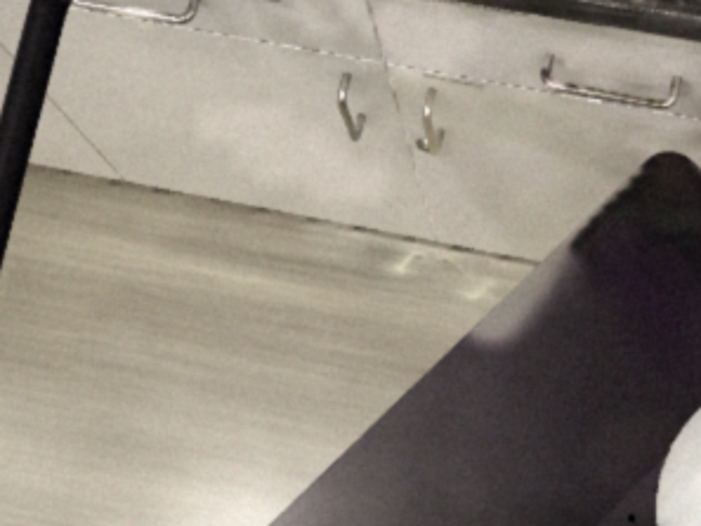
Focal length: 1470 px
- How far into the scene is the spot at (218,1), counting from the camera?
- about 1.2 m
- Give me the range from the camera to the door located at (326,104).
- about 1.4 m
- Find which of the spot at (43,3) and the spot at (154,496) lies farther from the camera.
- the spot at (154,496)
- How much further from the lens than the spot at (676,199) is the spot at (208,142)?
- about 0.6 m
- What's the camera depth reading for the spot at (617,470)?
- about 1.0 m
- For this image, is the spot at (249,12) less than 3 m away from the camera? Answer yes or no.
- yes
